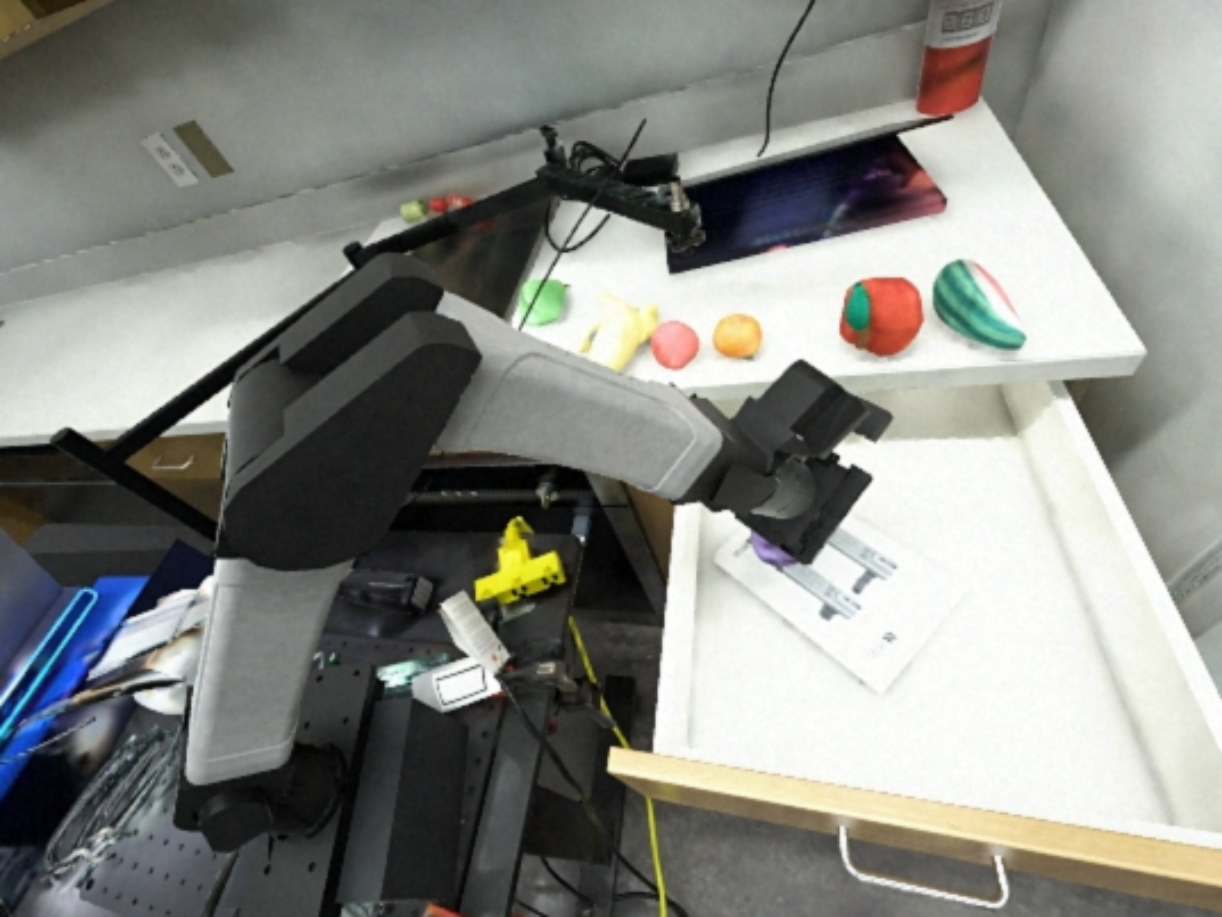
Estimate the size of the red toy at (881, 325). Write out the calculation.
Actual span ≈ 7.7 cm
Edges: (881, 278), (881, 356)
Span in the image = 356 − 278 = 78 px
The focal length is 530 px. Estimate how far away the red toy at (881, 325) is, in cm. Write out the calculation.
Distance from the camera = focal length × actual span ÷ span in the image = 530 × 7.7 ÷ 78 = 52.3 cm
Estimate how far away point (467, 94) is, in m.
1.01
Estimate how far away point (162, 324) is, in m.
1.25
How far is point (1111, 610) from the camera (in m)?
0.47
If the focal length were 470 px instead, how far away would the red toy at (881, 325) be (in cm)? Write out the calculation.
Distance from the camera = focal length × actual span ÷ span in the image = 470 × 7.7 ÷ 78 = 46.4 cm
